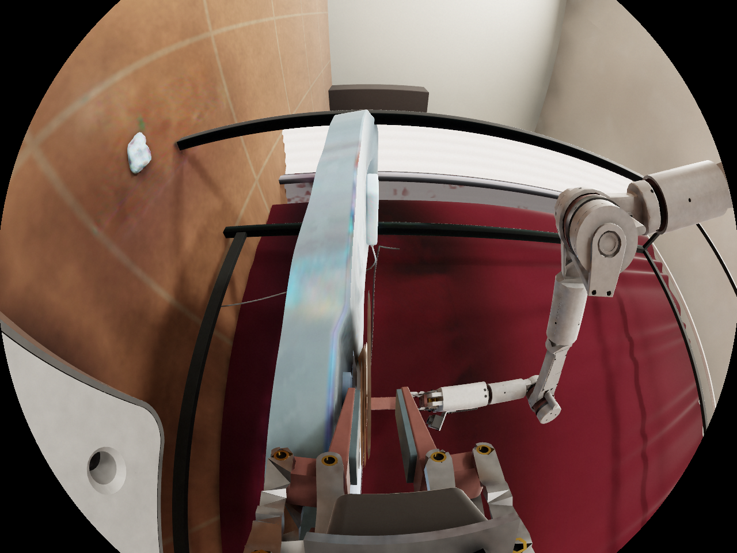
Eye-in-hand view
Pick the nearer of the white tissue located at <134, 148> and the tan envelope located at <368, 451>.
The tan envelope.
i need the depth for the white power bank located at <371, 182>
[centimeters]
47.6 cm.
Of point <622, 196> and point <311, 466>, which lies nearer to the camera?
Point <311, 466>.
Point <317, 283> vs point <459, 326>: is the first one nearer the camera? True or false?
True.
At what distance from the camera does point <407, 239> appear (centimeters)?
96.1 cm.
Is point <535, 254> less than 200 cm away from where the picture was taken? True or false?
True.
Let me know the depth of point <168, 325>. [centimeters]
45.4 cm.
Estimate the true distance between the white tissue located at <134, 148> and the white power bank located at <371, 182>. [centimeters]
48.2 cm.
